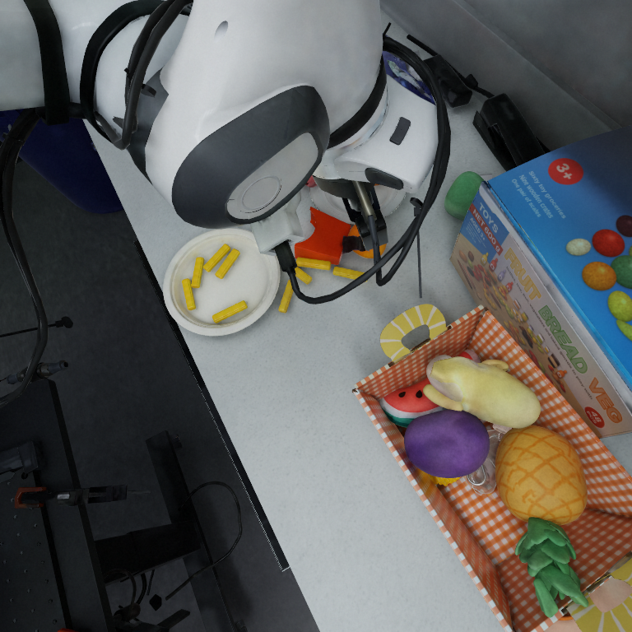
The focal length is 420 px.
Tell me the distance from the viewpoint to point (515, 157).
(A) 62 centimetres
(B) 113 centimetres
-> (A)
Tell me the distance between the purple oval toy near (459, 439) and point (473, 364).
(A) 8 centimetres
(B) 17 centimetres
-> (A)
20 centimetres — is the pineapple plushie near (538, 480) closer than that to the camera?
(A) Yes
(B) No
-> (B)
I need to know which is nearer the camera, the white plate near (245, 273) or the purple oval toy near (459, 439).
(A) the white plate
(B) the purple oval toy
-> (B)
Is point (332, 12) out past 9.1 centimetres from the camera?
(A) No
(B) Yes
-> (B)
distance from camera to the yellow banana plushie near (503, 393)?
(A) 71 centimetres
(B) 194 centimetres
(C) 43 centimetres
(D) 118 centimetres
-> (C)
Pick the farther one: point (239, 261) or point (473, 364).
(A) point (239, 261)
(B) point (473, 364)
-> (A)
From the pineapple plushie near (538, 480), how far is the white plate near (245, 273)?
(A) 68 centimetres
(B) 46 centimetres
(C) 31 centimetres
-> (B)
